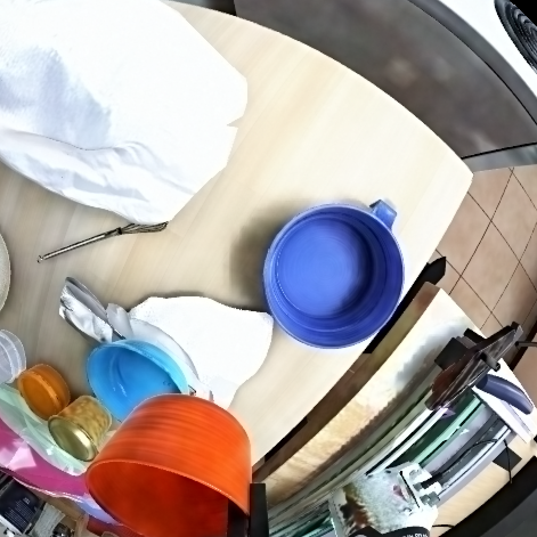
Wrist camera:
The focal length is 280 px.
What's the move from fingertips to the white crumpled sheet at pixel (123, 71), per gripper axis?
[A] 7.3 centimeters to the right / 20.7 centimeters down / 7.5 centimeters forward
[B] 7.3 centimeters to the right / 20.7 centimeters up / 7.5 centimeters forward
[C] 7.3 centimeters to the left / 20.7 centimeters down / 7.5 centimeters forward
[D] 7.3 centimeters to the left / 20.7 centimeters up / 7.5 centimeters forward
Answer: D
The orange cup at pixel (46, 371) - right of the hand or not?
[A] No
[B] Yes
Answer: A
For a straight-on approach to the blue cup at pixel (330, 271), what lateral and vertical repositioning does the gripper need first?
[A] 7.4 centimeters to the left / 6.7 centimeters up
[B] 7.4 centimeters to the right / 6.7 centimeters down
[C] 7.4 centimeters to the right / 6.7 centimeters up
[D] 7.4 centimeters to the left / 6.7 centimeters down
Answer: C
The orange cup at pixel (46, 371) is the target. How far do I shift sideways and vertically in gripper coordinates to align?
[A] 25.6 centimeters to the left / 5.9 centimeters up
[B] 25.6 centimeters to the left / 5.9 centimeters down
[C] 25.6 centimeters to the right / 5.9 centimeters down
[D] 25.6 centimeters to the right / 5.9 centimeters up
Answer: B
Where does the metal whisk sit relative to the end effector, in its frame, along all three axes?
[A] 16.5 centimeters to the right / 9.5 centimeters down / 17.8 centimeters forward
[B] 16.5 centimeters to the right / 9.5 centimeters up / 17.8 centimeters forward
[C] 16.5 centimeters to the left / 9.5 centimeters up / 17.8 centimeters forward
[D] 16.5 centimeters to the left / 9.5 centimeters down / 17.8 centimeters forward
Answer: C
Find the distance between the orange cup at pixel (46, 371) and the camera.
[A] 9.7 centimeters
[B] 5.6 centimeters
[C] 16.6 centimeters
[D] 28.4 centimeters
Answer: D
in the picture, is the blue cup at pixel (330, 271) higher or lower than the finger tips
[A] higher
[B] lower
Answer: A
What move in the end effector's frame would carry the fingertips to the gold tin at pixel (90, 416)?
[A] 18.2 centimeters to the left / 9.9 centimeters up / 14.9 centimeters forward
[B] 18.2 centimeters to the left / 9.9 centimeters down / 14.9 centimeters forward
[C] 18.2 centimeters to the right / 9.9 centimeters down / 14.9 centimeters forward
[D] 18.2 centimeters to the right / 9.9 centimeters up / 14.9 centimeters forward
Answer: B
